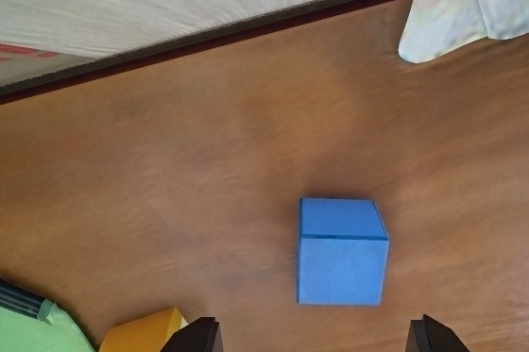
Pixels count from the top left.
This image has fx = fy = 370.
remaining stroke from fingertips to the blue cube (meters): 0.022
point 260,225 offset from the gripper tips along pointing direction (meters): 0.051
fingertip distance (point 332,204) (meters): 0.050
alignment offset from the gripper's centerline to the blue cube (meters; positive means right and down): (0.006, -0.004)
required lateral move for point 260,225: left
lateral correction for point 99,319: left
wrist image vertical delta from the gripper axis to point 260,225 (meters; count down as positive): -0.008
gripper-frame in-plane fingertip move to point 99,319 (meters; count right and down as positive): (-0.098, 0.043)
